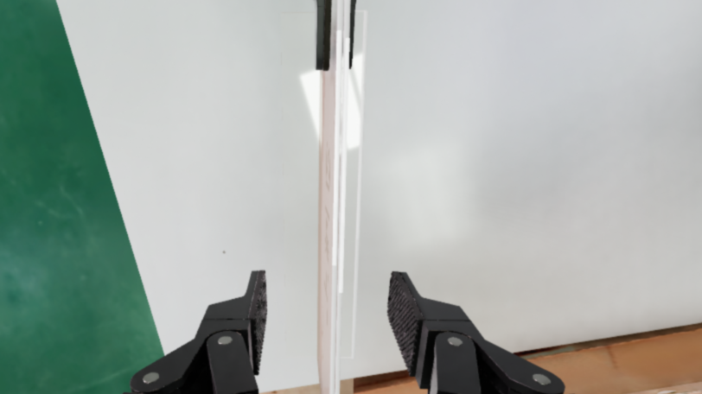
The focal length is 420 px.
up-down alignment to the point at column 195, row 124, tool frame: 3.5 cm up
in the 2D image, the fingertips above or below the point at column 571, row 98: below
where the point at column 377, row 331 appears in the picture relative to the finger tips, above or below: below
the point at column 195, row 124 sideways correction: 11.5 cm to the left
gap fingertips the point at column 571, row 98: 35.0 cm
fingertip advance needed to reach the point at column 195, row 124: 29.5 cm
